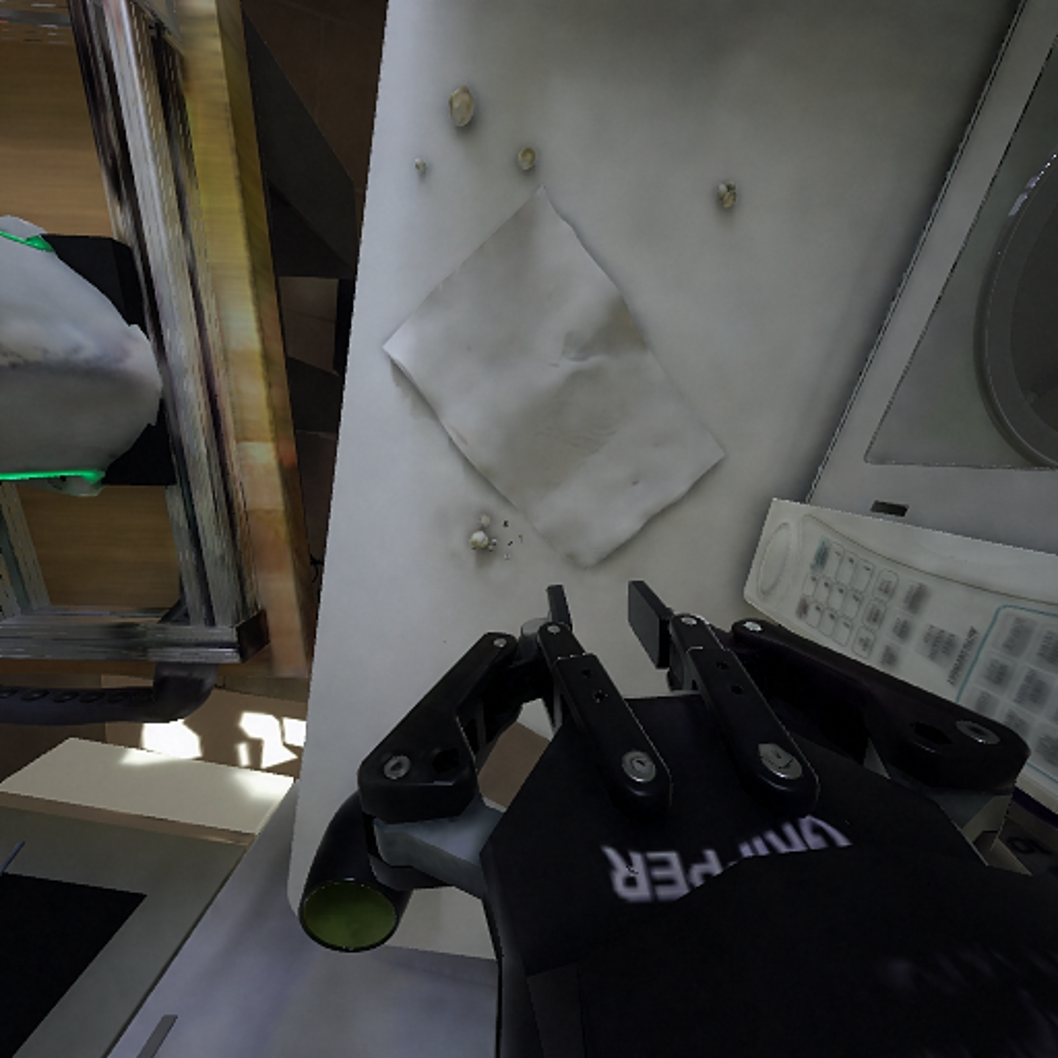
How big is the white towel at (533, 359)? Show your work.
Physical span ~ 27.4 cm
Edges: (461, 263), (651, 516)
Span in pixels = sqrt((651 - 461)**2 + (516 - 263)**2) = 316 px
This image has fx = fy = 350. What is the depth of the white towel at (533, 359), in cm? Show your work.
Depth = focal length * physical span / span in pixels = 350 * 27.4 / 316 = 30.3 cm
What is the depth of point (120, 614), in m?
0.340
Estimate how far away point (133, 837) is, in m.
1.001
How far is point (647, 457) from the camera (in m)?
0.328
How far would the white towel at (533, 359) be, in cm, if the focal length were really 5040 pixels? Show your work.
Depth = focal length * physical span / span in pixels = 5040 * 27.4 / 316 = 437.0 cm
